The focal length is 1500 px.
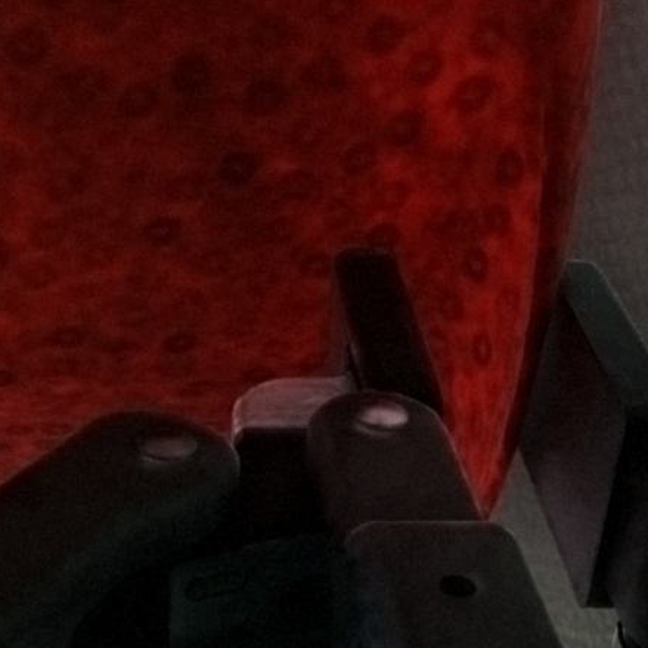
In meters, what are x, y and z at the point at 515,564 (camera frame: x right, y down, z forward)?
(0.013, 0.016, 0.101)

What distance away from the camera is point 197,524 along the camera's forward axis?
0.380 feet

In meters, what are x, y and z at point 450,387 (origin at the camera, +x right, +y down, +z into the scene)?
(0.016, 0.008, 0.195)

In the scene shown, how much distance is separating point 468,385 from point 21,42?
2.81 inches

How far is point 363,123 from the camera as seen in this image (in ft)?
0.566

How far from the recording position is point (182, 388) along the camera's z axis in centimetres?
20.3

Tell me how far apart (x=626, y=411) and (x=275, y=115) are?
0.179ft

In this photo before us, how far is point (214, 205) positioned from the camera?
0.574 feet

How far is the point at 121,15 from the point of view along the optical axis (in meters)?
0.156

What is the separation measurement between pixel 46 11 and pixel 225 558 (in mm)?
65

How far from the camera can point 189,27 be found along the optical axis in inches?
6.26

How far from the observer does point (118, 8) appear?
0.155 m

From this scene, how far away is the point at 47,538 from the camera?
10.7 cm

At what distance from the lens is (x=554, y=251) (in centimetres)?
15.3

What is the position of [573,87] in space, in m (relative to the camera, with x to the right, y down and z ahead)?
(0.024, -0.023, 0.147)

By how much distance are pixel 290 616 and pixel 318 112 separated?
0.215 feet
